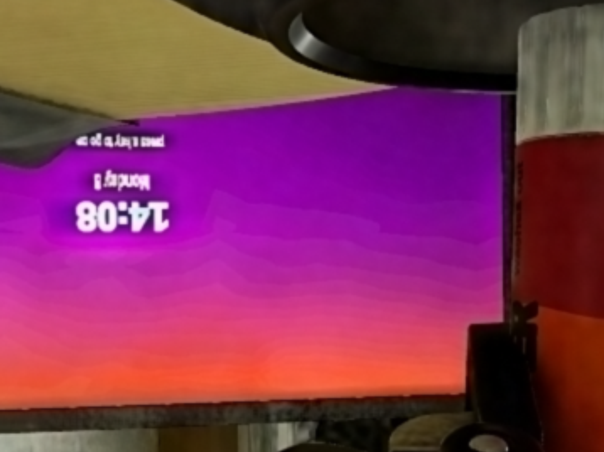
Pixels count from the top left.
Along the viewing direction, how far away is the spot at pixel x=399, y=85 in inches? Answer in JSON.
Answer: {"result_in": 8.0}
How far is the spot at pixel x=481, y=167 from me, looking through this camera in inches? Answer in JSON.
Answer: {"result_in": 30.3}
When you look at this picture and think about how far things are from the camera, which would you say is nearer, the spot at pixel x=587, y=363 or the spot at pixel x=510, y=223? Answer in JSON.
Answer: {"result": "spot at pixel x=587, y=363"}
does the spot at pixel x=378, y=34 sit closer to the lens than the spot at pixel x=552, y=307 does
Answer in JSON.
Answer: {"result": false}
Is it more than 57 inches from the camera to the spot at pixel x=184, y=176? Answer in JSON.
Answer: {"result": false}
Q: distance between the spot at pixel x=510, y=223 and the spot at pixel x=587, y=363 in inches? Answer in JSON.
Answer: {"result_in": 25.0}
